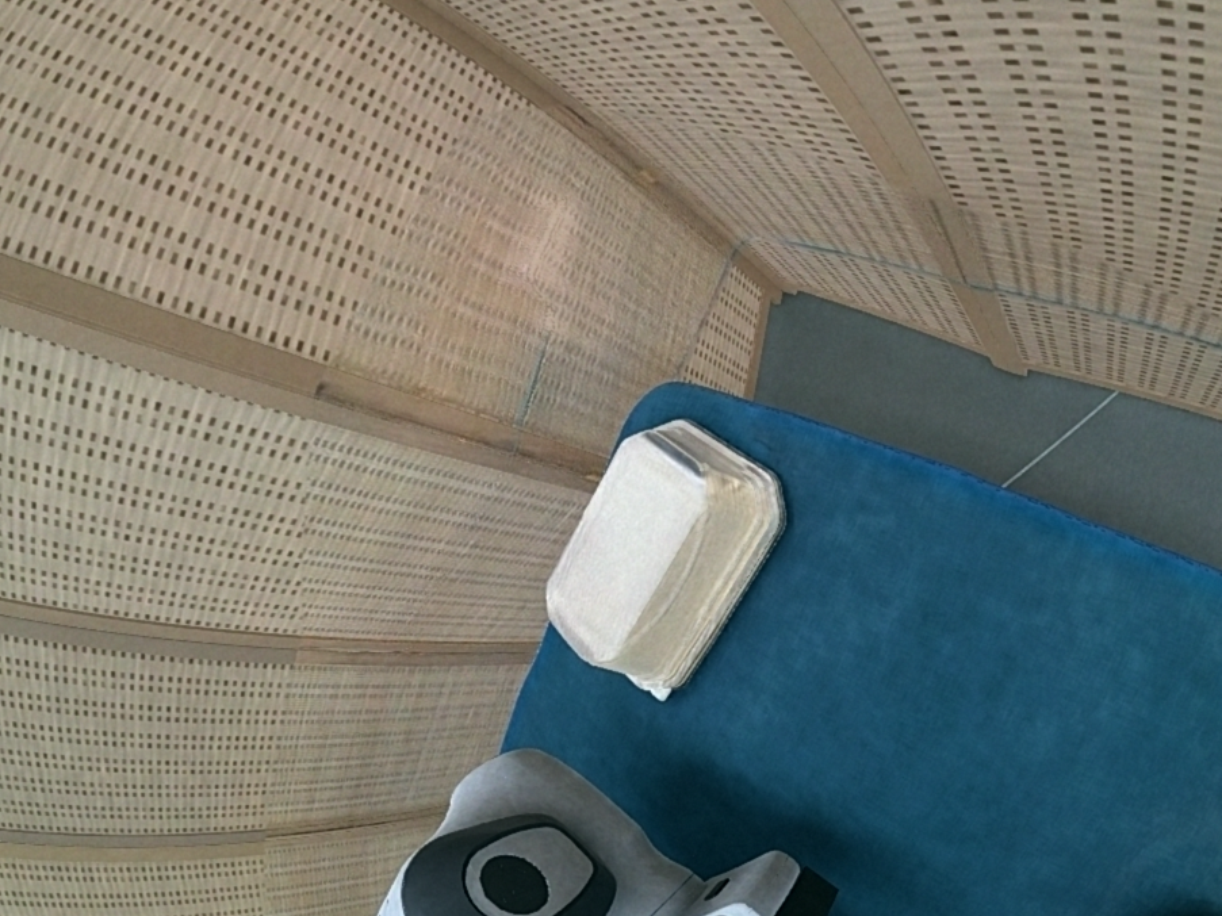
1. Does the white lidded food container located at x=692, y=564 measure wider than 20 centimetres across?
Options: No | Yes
No
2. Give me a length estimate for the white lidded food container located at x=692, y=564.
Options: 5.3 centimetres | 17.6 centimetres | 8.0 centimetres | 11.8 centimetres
17.6 centimetres
